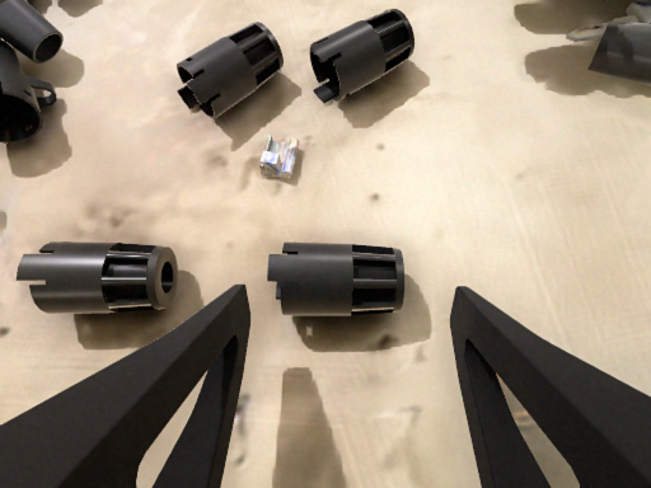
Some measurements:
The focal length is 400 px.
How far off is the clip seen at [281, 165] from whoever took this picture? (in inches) 6.4 in.
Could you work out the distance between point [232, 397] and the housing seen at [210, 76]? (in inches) 4.7 in.
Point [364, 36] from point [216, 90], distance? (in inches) 2.4 in.
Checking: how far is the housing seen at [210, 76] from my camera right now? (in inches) 6.1 in.
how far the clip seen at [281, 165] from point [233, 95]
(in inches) 1.4 in.
